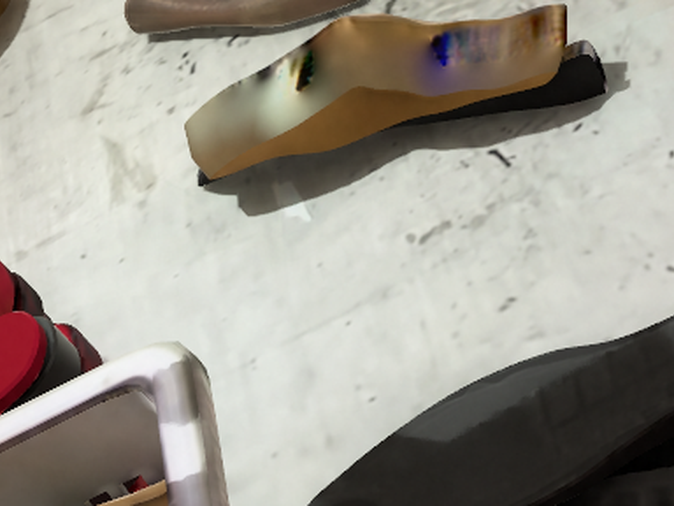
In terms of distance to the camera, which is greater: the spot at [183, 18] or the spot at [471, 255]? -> The spot at [183, 18], it's more distant.
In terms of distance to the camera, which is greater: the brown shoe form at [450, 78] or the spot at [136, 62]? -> The spot at [136, 62], it's more distant.
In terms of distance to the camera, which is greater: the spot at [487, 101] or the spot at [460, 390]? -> The spot at [487, 101], it's more distant.
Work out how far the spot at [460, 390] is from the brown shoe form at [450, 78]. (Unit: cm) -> It comes to 18.2 cm.
